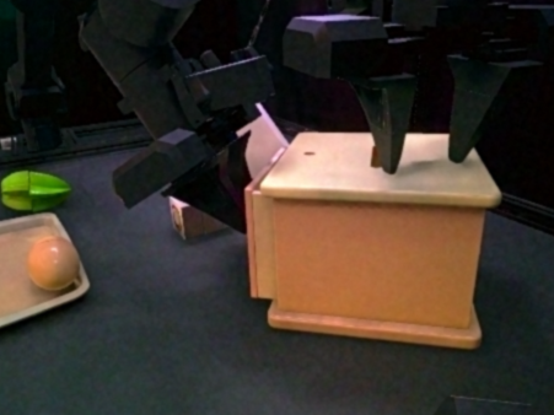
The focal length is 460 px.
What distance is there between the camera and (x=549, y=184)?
0.480 m

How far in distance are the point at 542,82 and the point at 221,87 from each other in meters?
0.334

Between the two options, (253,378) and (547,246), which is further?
(547,246)

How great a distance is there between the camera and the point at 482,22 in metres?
0.259

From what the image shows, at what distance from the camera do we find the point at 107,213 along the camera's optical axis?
0.568 meters

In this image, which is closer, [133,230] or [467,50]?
[467,50]

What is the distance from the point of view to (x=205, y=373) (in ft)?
0.995

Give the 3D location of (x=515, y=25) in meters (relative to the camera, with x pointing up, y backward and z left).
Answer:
(0.117, -0.295, -0.153)

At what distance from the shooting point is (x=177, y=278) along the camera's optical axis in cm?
41.7

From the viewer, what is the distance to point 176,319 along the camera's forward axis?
35.9 centimetres

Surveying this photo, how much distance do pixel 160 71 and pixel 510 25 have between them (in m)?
0.244

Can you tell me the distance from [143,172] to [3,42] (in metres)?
0.798

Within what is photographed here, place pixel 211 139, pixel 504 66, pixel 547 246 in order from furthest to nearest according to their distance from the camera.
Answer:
pixel 547 246, pixel 211 139, pixel 504 66

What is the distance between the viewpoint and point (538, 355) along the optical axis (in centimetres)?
30.7

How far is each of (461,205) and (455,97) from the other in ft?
0.295

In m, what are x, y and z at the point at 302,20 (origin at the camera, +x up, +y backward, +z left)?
(0.106, -0.258, -0.014)

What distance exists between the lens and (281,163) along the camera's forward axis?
1.128 ft
